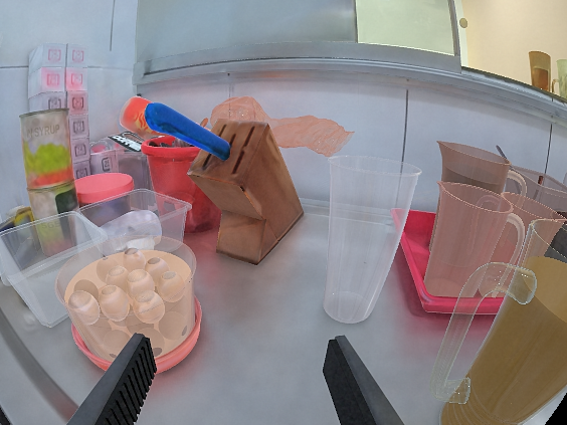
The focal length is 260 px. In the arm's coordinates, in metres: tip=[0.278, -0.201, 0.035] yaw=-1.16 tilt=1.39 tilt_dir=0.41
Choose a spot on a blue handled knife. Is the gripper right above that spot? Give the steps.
Blue handled knife: pixel (176, 123)
Spot straight below the gripper: (241, 421)
Offset right in the picture: about -0.059 m
Offset up in the picture: about 0.146 m
Picture right, in the arm's axes = (cos(yaw), sin(yaw)) = (cos(-1.16), sin(-1.16)) = (0.399, -0.917)
Picture up, in the arm's axes = (-sin(yaw), cos(yaw)) = (0.917, 0.399)
Move = offset right * picture right + offset up * picture up = -0.059 * (0.399, -0.917) + 0.146 * (0.917, 0.399) = (0.110, 0.112) m
Goal = tip + move = (0.278, -0.201) + (0.110, 0.112) = (0.388, -0.089) m
Length of the move = sqrt(0.110^2 + 0.112^2) = 0.157 m
Lined up (within 0.02 m)? 0.157 >= 0.02, so no
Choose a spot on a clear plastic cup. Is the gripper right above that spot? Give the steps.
Clear plastic cup: pixel (371, 190)
Spot straight below the gripper: (241, 421)
Offset right in the picture: about 0.097 m
Offset up in the picture: about 0.091 m
Picture right, in the arm's axes = (cos(yaw), sin(yaw)) = (cos(-1.16), sin(-1.16)) = (0.399, -0.917)
Picture up, in the arm's axes = (-sin(yaw), cos(yaw)) = (0.917, 0.399)
Move = offset right * picture right + offset up * picture up = 0.097 * (0.399, -0.917) + 0.091 * (0.917, 0.399) = (0.122, -0.053) m
Goal = tip + move = (0.278, -0.201) + (0.122, -0.053) = (0.400, -0.254) m
Length of the move = sqrt(0.122^2 + (-0.053)^2) = 0.133 m
Lined up (within 0.02 m)? 0.133 >= 0.02, so no
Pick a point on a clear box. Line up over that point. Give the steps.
Clear box: pixel (19, 248)
Spot straight below the gripper: (241, 421)
Offset right in the picture: about -0.308 m
Offset up in the picture: about 0.140 m
Picture right, in the arm's axes = (cos(yaw), sin(yaw)) = (cos(-1.16), sin(-1.16)) = (0.399, -0.917)
Picture up, in the arm's axes = (-sin(yaw), cos(yaw)) = (0.917, 0.399)
Move = offset right * picture right + offset up * picture up = -0.308 * (0.399, -0.917) + 0.140 * (0.917, 0.399) = (0.005, 0.338) m
Goal = tip + move = (0.278, -0.201) + (0.005, 0.338) = (0.283, 0.137) m
Length of the move = sqrt(0.005^2 + 0.338^2) = 0.338 m
Lined up before the move (within 0.02 m)? 0.338 >= 0.02, so no
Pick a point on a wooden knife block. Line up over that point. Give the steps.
Wooden knife block: pixel (263, 182)
Spot straight below the gripper: (241, 421)
Offset right in the picture: about 0.025 m
Offset up in the picture: about 0.226 m
Picture right, in the arm's axes = (cos(yaw), sin(yaw)) = (cos(-1.16), sin(-1.16)) = (0.399, -0.917)
Picture up, in the arm's axes = (-sin(yaw), cos(yaw)) = (0.917, 0.399)
Move = offset right * picture right + offset up * picture up = 0.025 * (0.399, -0.917) + 0.226 * (0.917, 0.399) = (0.217, 0.067) m
Goal = tip + move = (0.278, -0.201) + (0.217, 0.067) = (0.495, -0.134) m
Length of the move = sqrt(0.217^2 + 0.067^2) = 0.227 m
Lined up before the move (within 0.02 m)? 0.227 >= 0.02, so no
